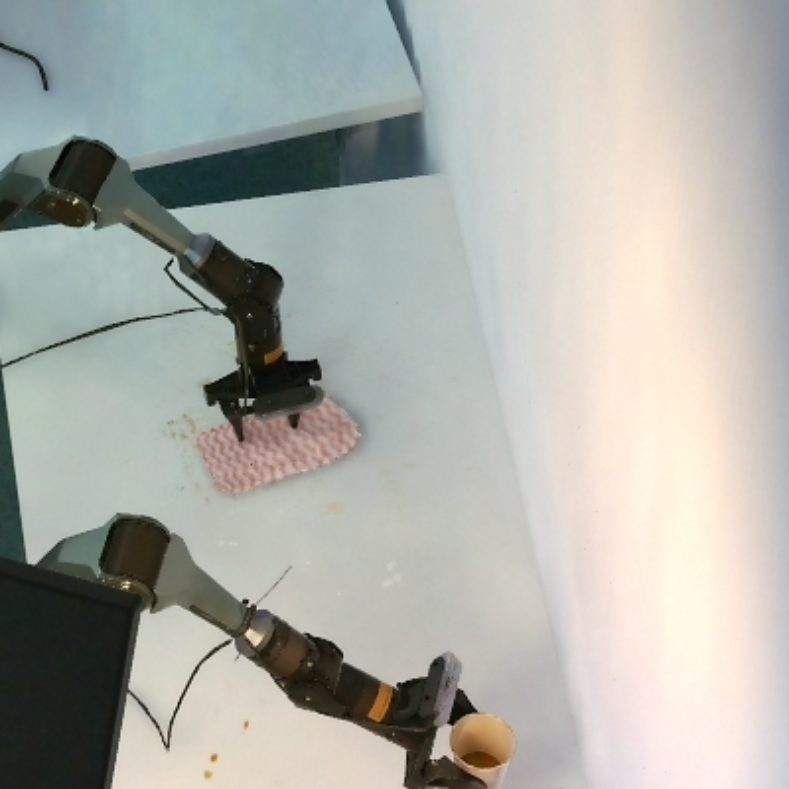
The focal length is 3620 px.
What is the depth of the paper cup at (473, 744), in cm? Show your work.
Physical size ≈ 7.4 cm
Edge pixels: (450, 735), (510, 759)
Size in pixels = √((510 - 450)² + (759 - 735)²) = 65 px
Depth = focal length × physical size / size in pixels = 3620 × 7.4 / 65 = 412.1 cm
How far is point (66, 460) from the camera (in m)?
4.47
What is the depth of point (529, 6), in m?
3.96
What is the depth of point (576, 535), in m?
4.04
